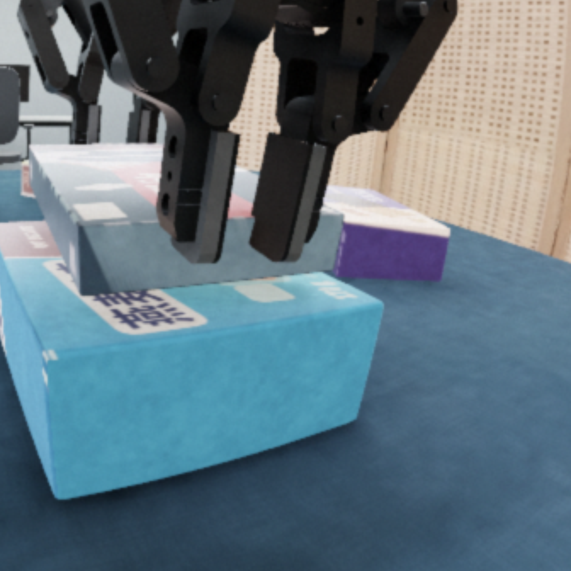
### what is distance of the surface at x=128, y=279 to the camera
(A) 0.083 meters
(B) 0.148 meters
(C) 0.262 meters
B

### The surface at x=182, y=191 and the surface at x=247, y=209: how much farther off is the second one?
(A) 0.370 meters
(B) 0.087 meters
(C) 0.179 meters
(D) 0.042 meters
D

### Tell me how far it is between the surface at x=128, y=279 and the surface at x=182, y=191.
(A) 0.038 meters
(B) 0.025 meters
A

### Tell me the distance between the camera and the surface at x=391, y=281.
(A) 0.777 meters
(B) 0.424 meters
B

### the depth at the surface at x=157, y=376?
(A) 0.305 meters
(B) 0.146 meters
B

